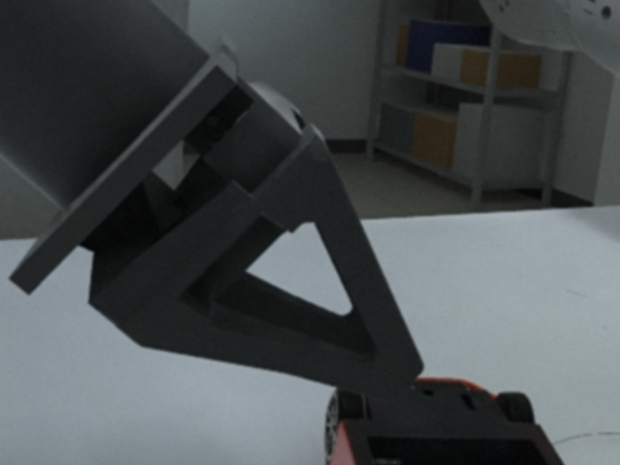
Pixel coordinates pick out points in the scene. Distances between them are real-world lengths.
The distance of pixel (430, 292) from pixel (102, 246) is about 35 centimetres.
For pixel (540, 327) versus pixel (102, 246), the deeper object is pixel (540, 327).
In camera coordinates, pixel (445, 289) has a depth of 56 centimetres.
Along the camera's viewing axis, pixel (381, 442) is 30 centimetres out.
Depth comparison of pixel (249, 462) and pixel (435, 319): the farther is pixel (435, 319).
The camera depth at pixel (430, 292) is 55 centimetres.
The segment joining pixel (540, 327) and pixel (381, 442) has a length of 24 centimetres.
